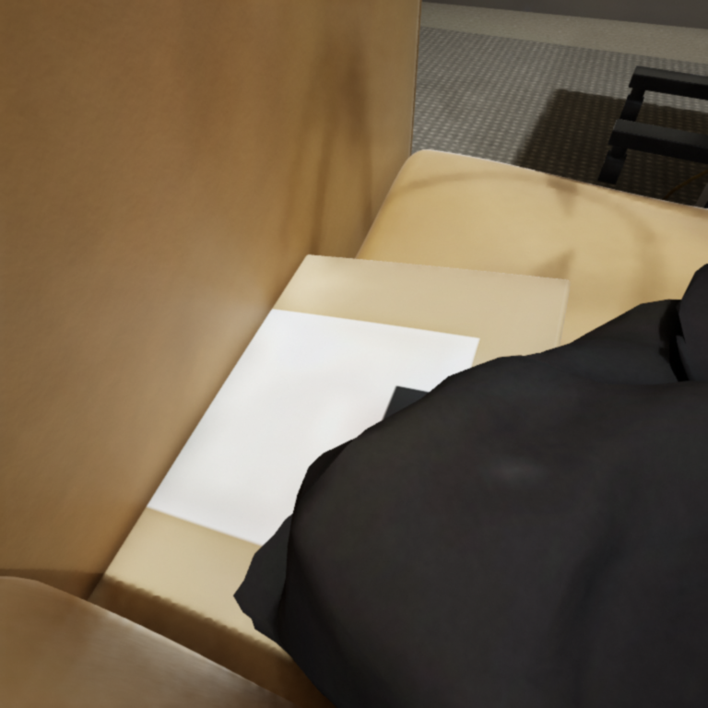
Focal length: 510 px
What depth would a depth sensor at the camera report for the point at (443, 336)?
approx. 0.265 metres
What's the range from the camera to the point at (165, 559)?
approx. 0.214 metres
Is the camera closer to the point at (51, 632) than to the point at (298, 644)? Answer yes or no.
yes
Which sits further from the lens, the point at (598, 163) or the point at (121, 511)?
the point at (598, 163)
